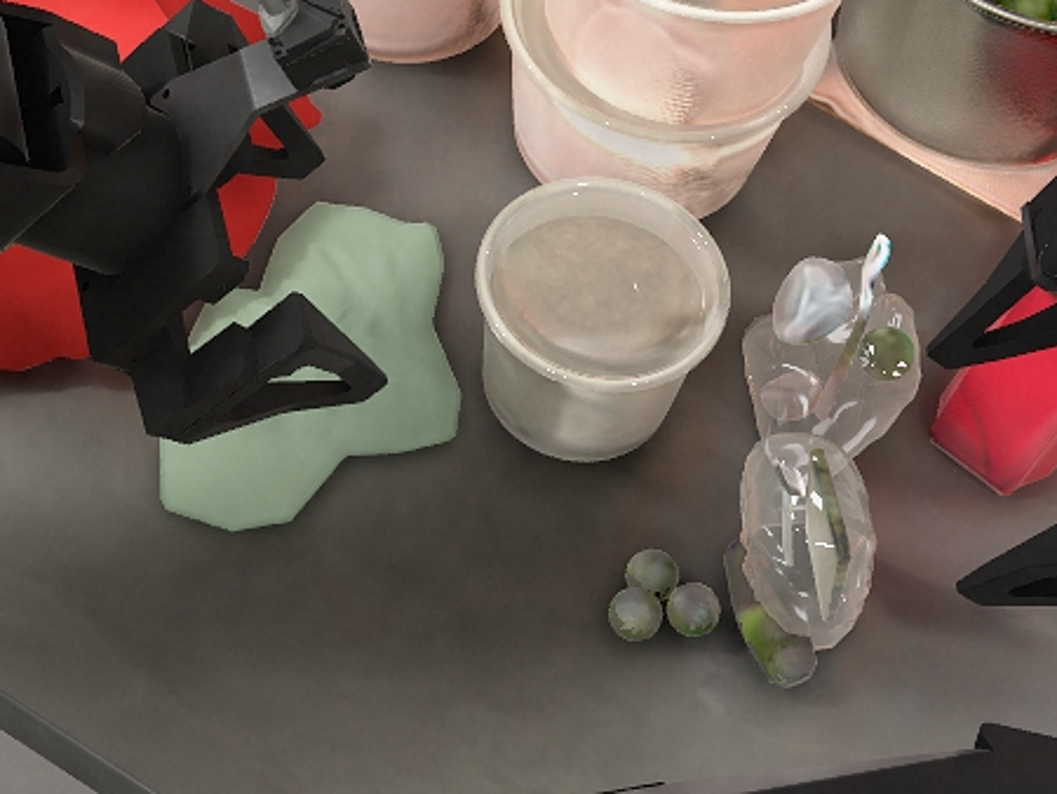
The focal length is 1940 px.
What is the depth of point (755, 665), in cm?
75.1
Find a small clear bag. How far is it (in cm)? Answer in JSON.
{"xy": [851, 391], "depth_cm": 74.6}
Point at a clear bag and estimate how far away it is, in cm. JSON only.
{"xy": [783, 623], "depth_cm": 72.3}
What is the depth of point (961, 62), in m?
0.838
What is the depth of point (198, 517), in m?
0.759
